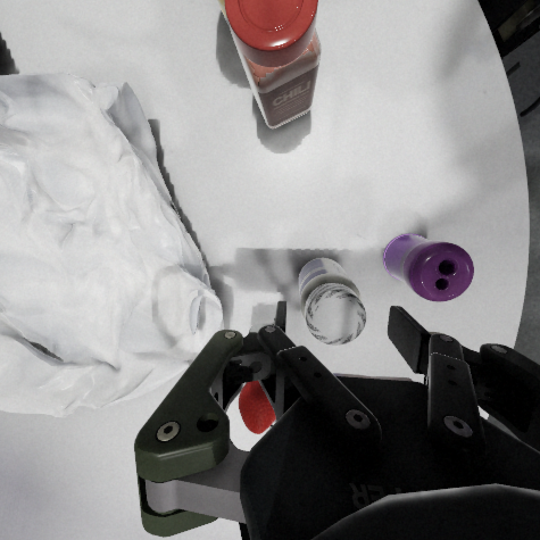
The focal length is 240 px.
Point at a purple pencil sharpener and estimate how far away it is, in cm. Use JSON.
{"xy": [391, 266], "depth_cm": 21.6}
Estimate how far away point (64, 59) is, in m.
0.222
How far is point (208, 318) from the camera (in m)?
0.215
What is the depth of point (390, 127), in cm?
21.2
